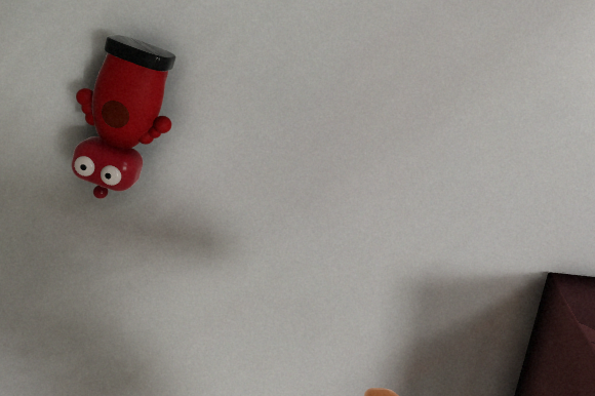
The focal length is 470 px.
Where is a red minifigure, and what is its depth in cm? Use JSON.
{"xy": [130, 103], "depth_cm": 11.9}
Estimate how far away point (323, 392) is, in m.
0.162
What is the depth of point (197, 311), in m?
0.155
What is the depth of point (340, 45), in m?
0.124
